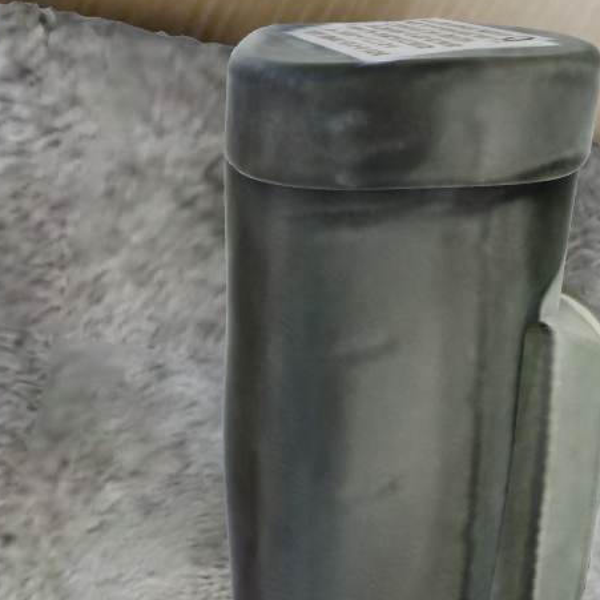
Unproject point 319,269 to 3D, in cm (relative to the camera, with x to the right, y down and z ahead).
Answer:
(0.3, -0.4, 13.1)

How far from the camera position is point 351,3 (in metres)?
0.193

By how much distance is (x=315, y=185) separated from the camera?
12.2cm

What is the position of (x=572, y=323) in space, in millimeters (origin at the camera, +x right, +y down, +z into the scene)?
(38, 3, 140)

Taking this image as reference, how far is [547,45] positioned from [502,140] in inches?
0.67

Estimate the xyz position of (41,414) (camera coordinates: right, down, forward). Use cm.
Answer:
(-5.0, 2.2, 19.8)

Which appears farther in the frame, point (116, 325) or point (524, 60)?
point (116, 325)

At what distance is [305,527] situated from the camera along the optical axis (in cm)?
14.3

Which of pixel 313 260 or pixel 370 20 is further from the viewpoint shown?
pixel 370 20

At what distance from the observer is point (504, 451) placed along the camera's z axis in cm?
14.2

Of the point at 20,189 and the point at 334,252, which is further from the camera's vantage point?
the point at 20,189

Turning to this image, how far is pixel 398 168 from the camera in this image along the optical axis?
119 millimetres

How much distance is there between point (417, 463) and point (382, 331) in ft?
0.066

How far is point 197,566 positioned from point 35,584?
1.35 inches

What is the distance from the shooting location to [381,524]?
0.142 meters

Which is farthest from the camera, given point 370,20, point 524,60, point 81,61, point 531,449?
point 370,20

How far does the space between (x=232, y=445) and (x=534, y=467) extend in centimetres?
4.3

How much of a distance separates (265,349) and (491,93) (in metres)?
0.045

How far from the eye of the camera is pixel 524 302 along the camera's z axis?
0.135 meters

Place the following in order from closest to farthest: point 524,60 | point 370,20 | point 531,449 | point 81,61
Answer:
1. point 524,60
2. point 531,449
3. point 81,61
4. point 370,20

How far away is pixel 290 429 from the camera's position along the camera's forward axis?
0.138m

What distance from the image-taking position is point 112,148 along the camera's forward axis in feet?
0.576
